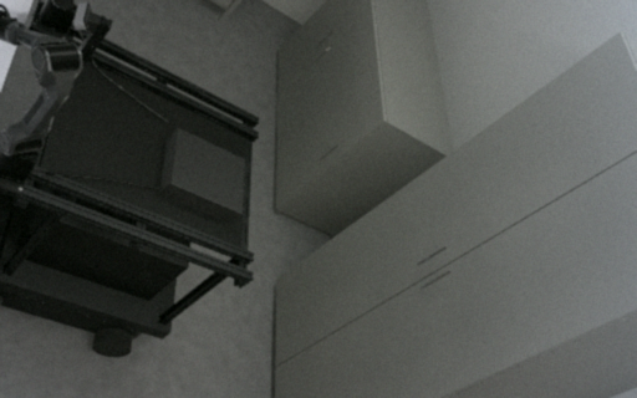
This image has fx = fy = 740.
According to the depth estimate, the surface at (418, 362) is 2.5 meters from the camera.
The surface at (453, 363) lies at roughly 2.4 meters from the camera.
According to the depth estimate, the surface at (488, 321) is 2.3 meters from the camera.
